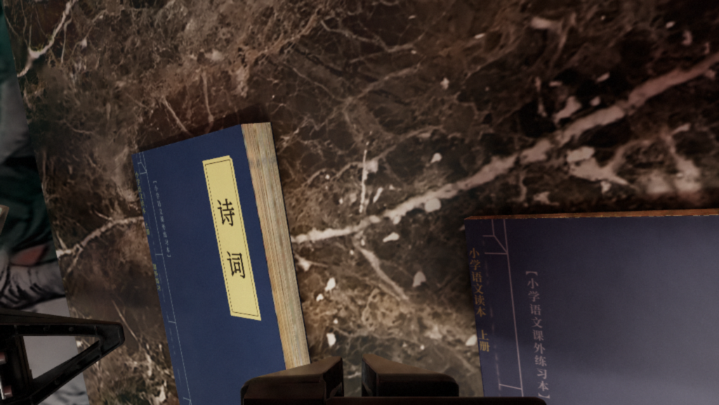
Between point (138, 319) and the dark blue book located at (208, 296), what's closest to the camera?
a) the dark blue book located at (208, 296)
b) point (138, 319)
a) the dark blue book located at (208, 296)
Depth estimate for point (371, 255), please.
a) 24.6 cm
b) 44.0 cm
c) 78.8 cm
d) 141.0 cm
a) 24.6 cm
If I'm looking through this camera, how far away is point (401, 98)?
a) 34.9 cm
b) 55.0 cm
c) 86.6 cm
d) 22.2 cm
d) 22.2 cm
